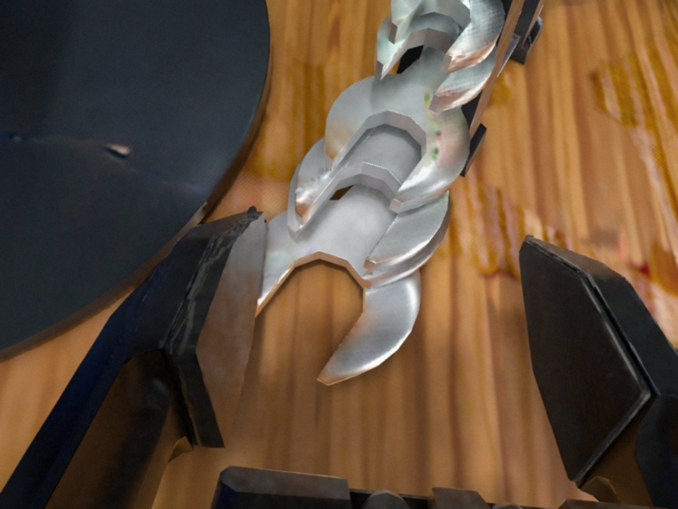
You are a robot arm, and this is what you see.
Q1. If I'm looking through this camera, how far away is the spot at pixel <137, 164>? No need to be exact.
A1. 12 centimeters

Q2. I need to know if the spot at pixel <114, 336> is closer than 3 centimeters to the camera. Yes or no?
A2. No

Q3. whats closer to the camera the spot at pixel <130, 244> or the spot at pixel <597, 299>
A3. The spot at pixel <597, 299>

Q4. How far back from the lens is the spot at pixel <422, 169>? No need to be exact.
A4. 9 centimeters

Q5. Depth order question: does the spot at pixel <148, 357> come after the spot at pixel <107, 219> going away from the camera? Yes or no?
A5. No

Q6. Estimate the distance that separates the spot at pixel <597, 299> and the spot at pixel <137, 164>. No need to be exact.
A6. 11 centimeters

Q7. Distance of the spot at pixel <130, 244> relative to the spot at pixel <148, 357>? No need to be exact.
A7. 6 centimeters

